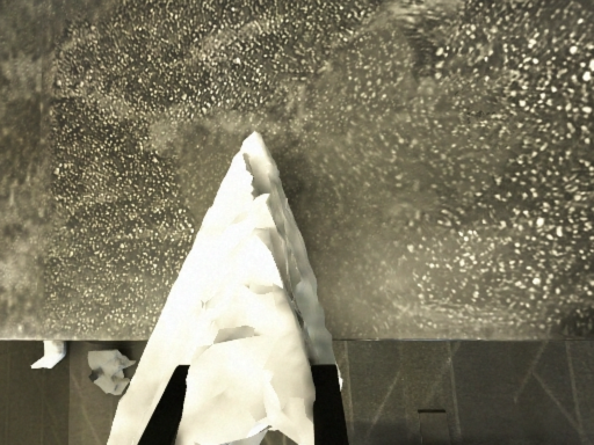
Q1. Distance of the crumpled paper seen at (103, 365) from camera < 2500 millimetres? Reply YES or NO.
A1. YES

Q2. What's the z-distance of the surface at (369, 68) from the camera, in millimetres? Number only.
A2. 202

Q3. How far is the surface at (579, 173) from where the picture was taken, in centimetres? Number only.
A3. 17.0

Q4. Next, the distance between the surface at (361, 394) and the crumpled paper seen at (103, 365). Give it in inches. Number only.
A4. 37.1

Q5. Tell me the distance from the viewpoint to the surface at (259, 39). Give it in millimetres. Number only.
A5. 223

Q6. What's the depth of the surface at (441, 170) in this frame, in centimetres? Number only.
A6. 18.7

